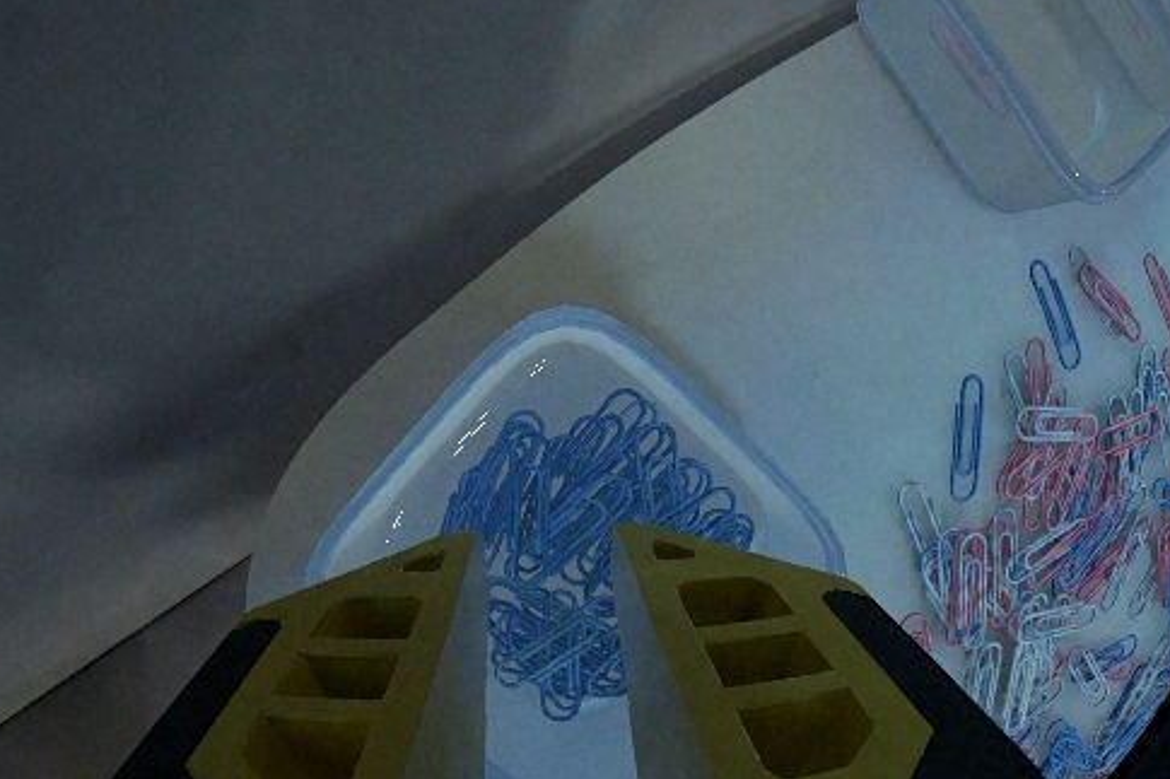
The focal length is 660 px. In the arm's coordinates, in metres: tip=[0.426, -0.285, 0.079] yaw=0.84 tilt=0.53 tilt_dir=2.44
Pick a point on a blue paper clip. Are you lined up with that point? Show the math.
Blue paper clip: pixel (546, 541)
Where the gripper would land: (547, 510)
Error right in the image ~ 0.000 m
Error up in the image ~ -0.006 m
Image right, in the arm's axes = (cos(yaw), sin(yaw)) = (cos(0.84), sin(0.84)) = (0.667, 0.745)
Image up, in the arm's axes = (-sin(yaw), cos(yaw)) = (-0.745, 0.667)
Move = error right * image right + error up * image up = 0.000 * (0.667, 0.745) + (-0.006) * (-0.745, 0.667) = (0.004, -0.004) m
Target = tip + move = (0.426, -0.285) + (0.004, -0.004) = (0.430, -0.289) m
Length of the move = sqrt(0.004**2 + (-0.004)**2) = 0.006 m
Lined up (within 0.02 m)? 0.006 < 0.02, so yes
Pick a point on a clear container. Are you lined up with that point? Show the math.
Clear container: pixel (985, 13)
Where the gripper would land: (547, 510)
Error right in the image ~ 0.127 m
Error up in the image ~ 0.118 m
Image right, in the arm's axes = (cos(yaw), sin(yaw)) = (cos(0.84), sin(0.84)) = (0.667, 0.745)
Image up, in the arm's axes = (-sin(yaw), cos(yaw)) = (-0.745, 0.667)
Move = error right * image right + error up * image up = 0.127 * (0.667, 0.745) + 0.118 * (-0.745, 0.667) = (-0.003, 0.173) m
Target = tip + move = (0.426, -0.285) + (-0.003, 0.173) = (0.423, -0.112) m
Length of the move = sqrt((-0.003)**2 + 0.173**2) = 0.173 m
Lined up (within 0.02 m)? 0.173 >= 0.02, so no
